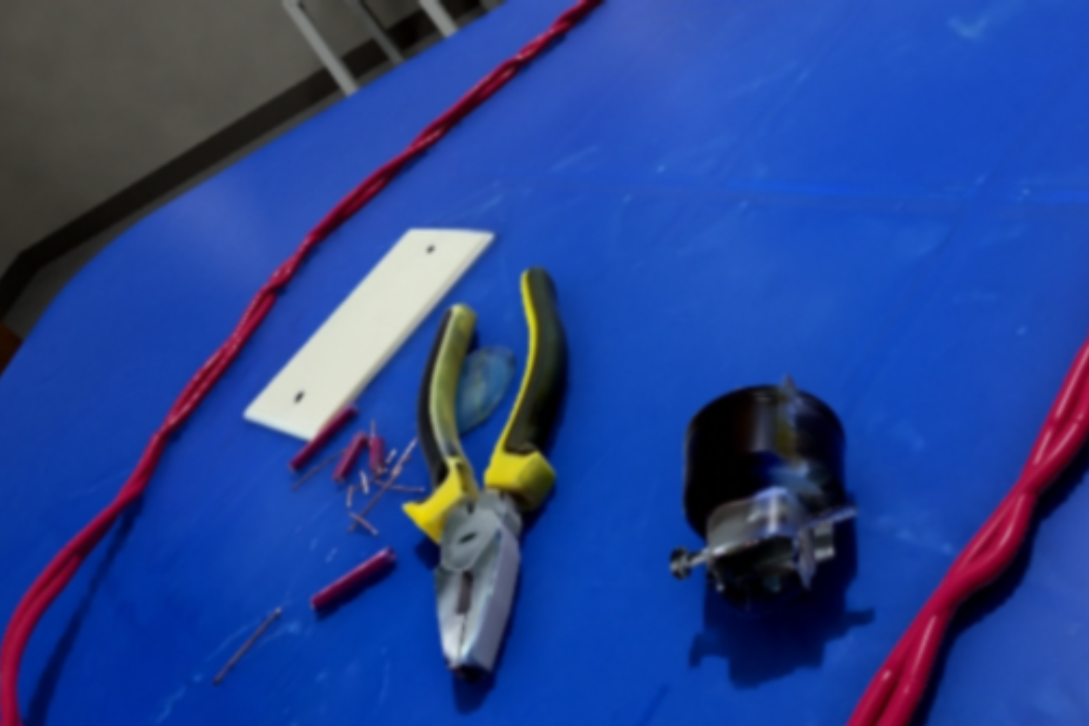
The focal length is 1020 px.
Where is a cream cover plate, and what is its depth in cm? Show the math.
Pixel: (407, 275)
Edges: (278, 431), (461, 229)
Apparent size = sqrt((461 - 278)**2 + (431 - 229)**2) = 273 px
Actual size ~ 11.3 cm
Depth = focal length * actual size / apparent size = 1020 * 11.3 / 273 = 42.2 cm
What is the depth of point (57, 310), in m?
0.682
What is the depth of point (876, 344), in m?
0.268
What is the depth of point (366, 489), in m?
0.338
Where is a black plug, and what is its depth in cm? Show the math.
Pixel: (765, 543)
Edges: (754, 617), (780, 386)
Apparent size = sqrt((780 - 754)**2 + (617 - 386)**2) = 232 px
Actual size ~ 4.9 cm
Depth = focal length * actual size / apparent size = 1020 * 4.9 / 232 = 21.5 cm
